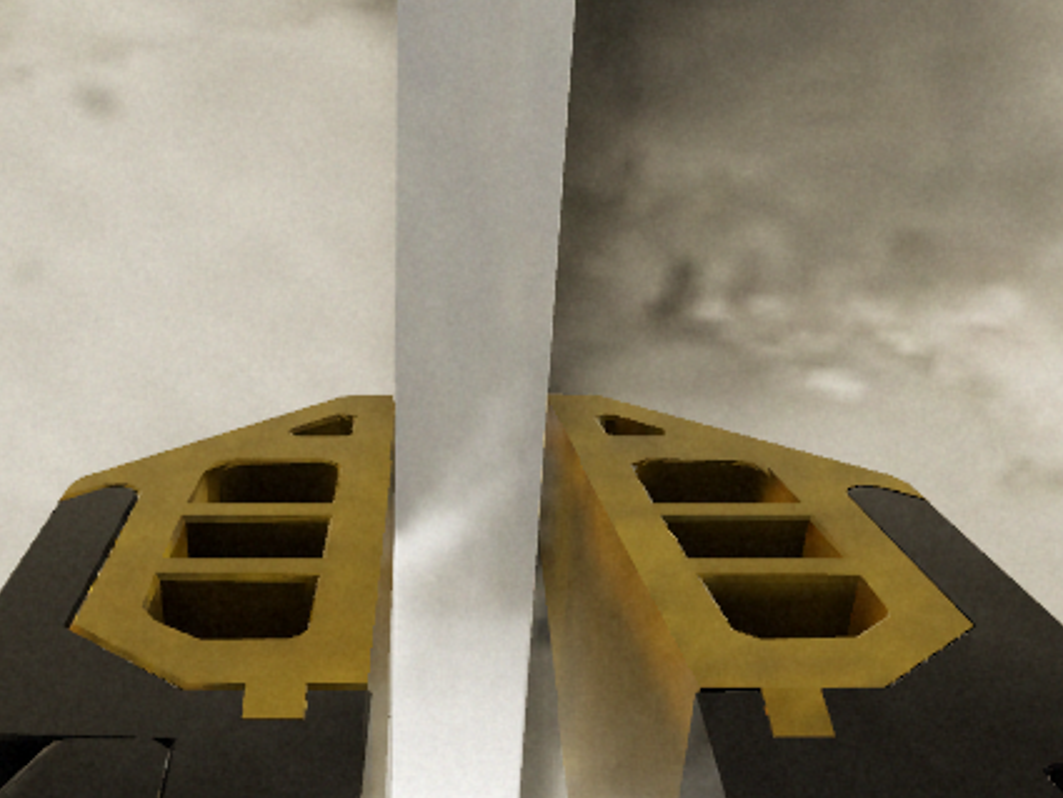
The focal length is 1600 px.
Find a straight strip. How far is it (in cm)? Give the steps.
Pixel: (473, 61)
Endpoints: (395, 207), (559, 211)
Apparent span = sqrt((559 - 395)^2 + (211 - 207)^2) = 164 px
Real span: about 1.4 cm
Depth = focal length * real span / apparent span = 1600 * 1.4 / 164 = 13.7 cm
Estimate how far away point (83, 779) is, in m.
0.083
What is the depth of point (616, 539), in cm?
11.7
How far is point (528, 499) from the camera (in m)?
0.154
